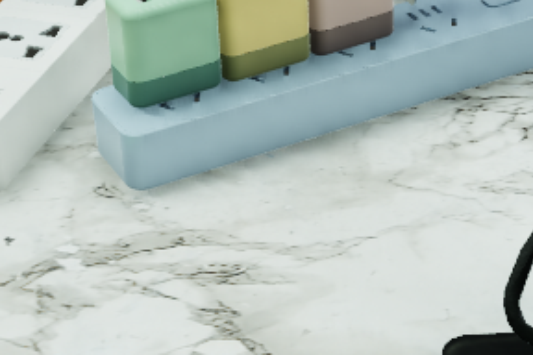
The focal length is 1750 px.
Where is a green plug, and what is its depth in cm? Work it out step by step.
Location: (173, 8)
Edges: (109, 45), (218, 34)
Apparent size = √((218 − 109)² + (45 − 34)²) = 110 px
Real size ≈ 4.4 cm
Distance = focal length × real size / apparent size = 1750 × 4.4 / 110 = 70.0 cm
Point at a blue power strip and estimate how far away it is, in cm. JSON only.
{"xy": [254, 117], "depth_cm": 73.2}
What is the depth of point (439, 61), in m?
0.774
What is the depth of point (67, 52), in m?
0.762
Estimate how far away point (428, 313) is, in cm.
65.0
